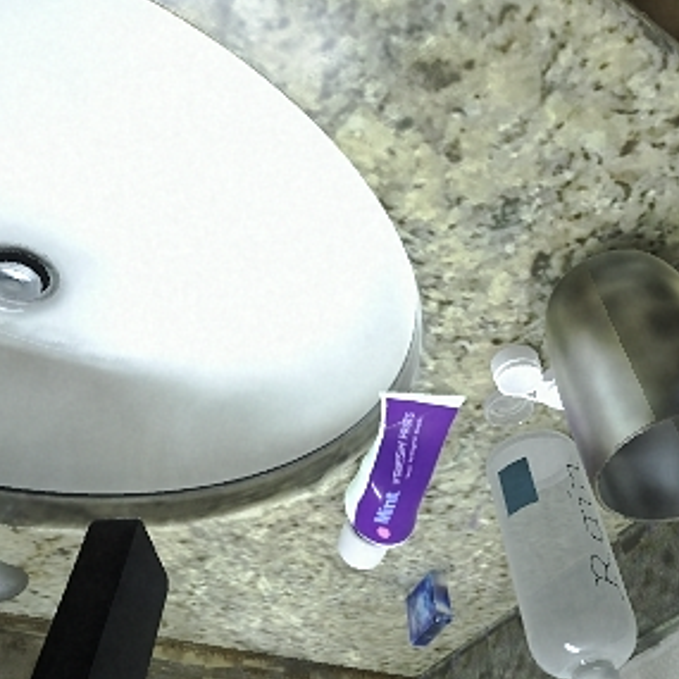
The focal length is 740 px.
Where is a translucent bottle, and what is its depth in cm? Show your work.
Location: (558, 542)
Edges: (531, 431), (591, 669)
Size in pixels = √((591 − 531)² + (669 − 431)²) = 245 px
True size ≈ 13.3 cm
Distance = focal length × true size ÷ size in pixels = 740 × 13.3 ÷ 245 = 40.2 cm
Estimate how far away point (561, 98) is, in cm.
31.1
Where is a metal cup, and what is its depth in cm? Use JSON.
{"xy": [634, 351], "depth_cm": 30.9}
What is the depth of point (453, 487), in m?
0.489
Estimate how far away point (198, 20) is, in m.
0.271
